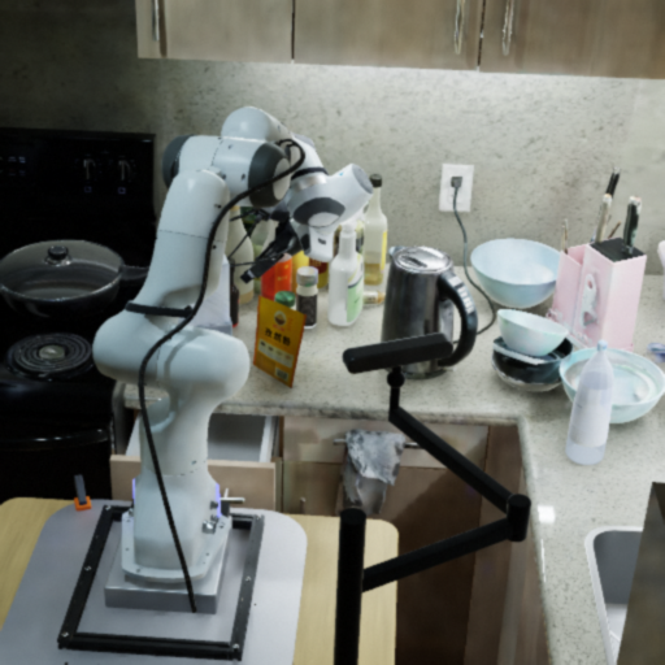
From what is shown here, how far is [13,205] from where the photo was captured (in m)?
2.911

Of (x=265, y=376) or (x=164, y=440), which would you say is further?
(x=265, y=376)

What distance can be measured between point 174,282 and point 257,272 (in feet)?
2.073

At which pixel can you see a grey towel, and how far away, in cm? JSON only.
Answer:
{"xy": [359, 490], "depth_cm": 264.5}

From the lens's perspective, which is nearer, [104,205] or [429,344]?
[429,344]

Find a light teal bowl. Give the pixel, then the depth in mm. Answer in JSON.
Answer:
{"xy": [617, 414], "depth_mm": 2499}

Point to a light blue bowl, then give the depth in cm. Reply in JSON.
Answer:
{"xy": [524, 263], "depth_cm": 302.5}

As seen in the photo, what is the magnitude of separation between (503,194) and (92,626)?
1.419m

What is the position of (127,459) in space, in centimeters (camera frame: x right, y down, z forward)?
(-38.5, 23.8, 247.0)

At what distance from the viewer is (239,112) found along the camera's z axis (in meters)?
2.208

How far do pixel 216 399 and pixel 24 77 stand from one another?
3.880ft

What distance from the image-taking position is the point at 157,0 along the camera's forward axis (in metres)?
2.500

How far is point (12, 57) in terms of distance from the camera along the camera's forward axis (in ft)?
9.434

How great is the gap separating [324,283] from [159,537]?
1.001 metres

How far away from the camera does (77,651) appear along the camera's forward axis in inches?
81.29

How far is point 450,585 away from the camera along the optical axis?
9.341ft

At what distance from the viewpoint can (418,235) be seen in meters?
3.063

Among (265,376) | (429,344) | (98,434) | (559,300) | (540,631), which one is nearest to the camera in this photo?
(429,344)

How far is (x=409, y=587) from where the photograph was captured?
2855 mm

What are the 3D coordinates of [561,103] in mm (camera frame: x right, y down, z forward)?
(504, -504, 2885)
